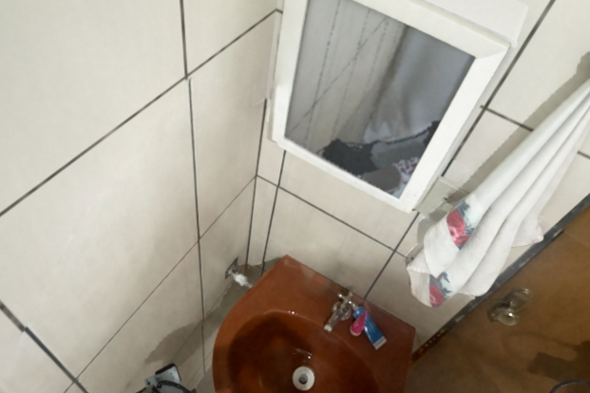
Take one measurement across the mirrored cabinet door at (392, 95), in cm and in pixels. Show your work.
Actual size ≈ 28.2 cm
Edges: (279, 38), (460, 129)
Size in the image = √((460 - 279)² + (129 - 38)²) = 203 px
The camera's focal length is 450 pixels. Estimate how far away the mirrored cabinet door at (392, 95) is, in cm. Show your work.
Depth = focal length × actual size / size in the image = 450 × 28.2 / 203 = 62.5 cm
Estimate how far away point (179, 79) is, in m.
0.606
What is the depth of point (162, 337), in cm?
107.4
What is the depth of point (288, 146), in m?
0.790
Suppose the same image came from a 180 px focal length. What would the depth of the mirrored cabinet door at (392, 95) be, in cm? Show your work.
Depth = focal length × actual size / size in the image = 180 × 28.2 / 203 = 25.0 cm
